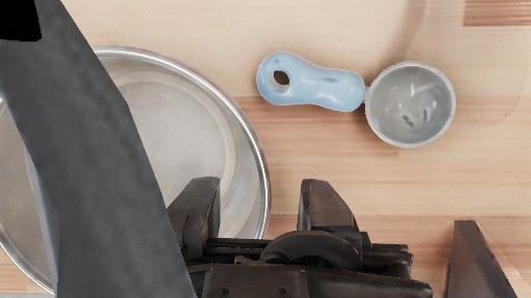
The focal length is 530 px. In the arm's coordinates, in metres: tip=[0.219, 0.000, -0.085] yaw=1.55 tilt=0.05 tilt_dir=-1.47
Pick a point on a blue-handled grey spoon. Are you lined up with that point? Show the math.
Blue-handled grey spoon: at (407, 92)
Spot straight below the gripper: (261, 185)
Offset right in the image ≈ 0.063 m
Offset up in the image ≈ 0.034 m
Image right, in the arm's axes = (cos(yaw), sin(yaw)) = (cos(1.55), sin(1.55)) = (0.021, 1.000)
Image up, in the arm's axes = (-sin(yaw), cos(yaw)) = (-1.000, 0.021)
Move = offset right * image right + offset up * image up = 0.063 * (0.021, 1.000) + 0.034 * (-1.000, 0.021) = (-0.033, 0.064) m
New position = tip + move = (0.219, 0.000) + (-0.033, 0.064) = (0.186, 0.064) m
Length of the move = sqrt((-0.033)^2 + 0.064^2) = 0.072 m
Lined up (within 0.02 m)? 0.072 >= 0.02, so no
